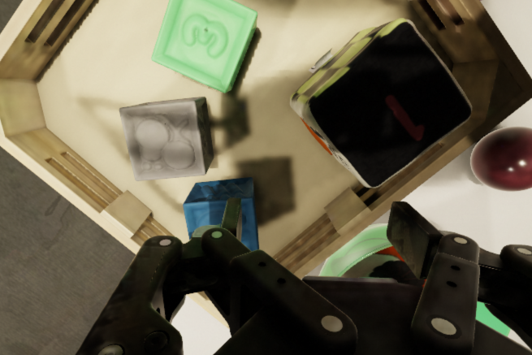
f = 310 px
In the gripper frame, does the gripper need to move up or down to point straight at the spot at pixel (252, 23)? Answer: To aim directly at the spot at pixel (252, 23), the end effector must shift, in its own frame, up.
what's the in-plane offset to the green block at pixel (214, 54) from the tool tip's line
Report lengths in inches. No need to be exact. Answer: Approximately 2 inches to the left and 3 inches up.
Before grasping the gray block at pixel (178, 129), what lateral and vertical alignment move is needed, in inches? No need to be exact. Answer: Shift 3 inches to the left and 1 inch up.
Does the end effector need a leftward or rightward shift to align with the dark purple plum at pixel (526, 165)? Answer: Easy: right.
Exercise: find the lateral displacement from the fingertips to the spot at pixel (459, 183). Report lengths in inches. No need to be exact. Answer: 6 inches to the right.
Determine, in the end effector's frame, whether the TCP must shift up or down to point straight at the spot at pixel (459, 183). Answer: For pointing at the spot at pixel (459, 183), the required vertical shift in the gripper frame is down.
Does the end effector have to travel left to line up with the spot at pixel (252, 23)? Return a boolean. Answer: True
